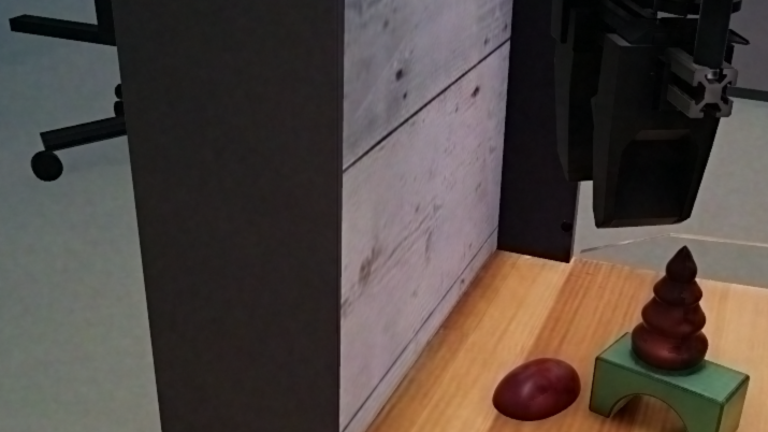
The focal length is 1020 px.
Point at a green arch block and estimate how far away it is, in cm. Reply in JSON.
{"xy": [707, 426], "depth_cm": 42.3}
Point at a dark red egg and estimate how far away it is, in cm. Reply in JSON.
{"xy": [546, 398], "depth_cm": 44.6}
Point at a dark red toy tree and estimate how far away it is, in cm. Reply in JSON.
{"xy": [674, 310], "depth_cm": 42.3}
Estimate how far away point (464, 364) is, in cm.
48.3
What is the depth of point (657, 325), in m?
0.425
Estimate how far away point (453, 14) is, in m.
0.439
